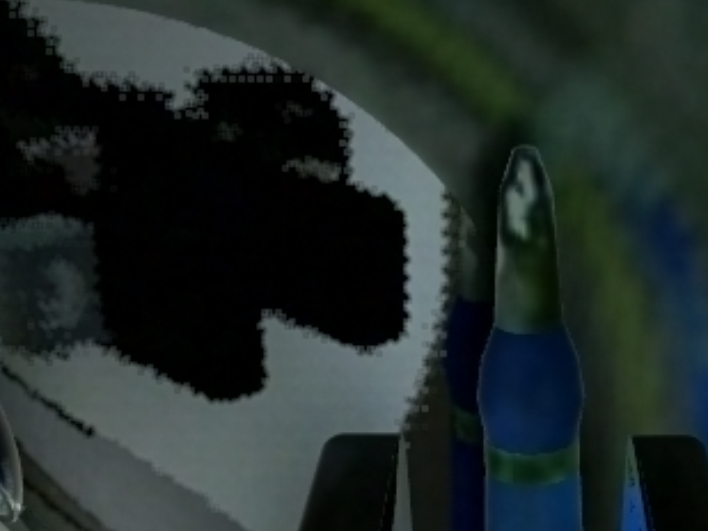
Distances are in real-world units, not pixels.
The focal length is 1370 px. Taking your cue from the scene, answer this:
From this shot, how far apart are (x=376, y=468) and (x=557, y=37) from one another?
5.0cm

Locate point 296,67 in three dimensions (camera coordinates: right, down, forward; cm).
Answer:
(-0.5, -2.0, 13.8)

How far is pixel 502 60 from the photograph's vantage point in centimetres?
14.1

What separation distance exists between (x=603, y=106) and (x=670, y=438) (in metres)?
0.04

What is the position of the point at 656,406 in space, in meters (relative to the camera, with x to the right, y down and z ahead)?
(0.036, 0.017, 0.159)

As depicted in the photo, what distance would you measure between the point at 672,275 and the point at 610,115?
0.069ft

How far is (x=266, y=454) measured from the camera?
14.9 centimetres

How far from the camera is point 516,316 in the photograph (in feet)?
0.47

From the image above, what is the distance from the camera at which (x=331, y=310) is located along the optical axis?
146 millimetres

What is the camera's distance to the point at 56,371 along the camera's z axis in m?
0.14

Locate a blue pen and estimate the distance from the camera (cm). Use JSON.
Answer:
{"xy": [525, 385], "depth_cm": 14.4}

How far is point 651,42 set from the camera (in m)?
0.12

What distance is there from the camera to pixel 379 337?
5.87 inches

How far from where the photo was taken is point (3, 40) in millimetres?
130
